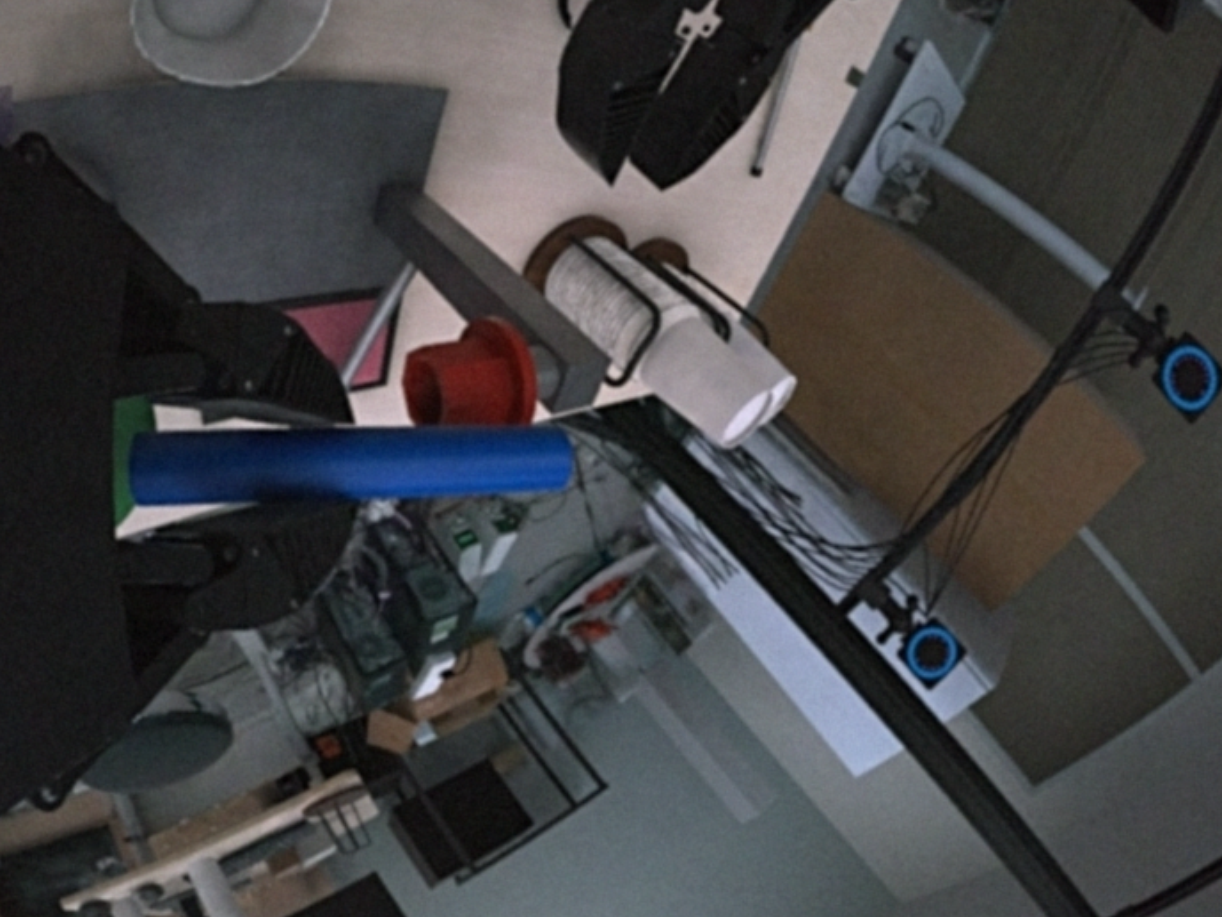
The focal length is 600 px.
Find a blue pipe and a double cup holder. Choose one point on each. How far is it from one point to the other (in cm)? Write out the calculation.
Blue pipe: pixel (528, 450), depth ≈ 19.1 cm
Double cup holder: pixel (556, 246), depth ≈ 44.3 cm
Gap across the image ≈ 17.1 cm
Depth gap = 44.3 - 19.1 = 25.2 cm
Straight-line distance = sqrt(gap across the image^2 + depth gap^2) = sqrt(17.1^2 + 25.2^2) = 30.5 cm
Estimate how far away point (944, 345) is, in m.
1.64
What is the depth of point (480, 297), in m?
0.27
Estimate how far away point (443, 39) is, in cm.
27.5
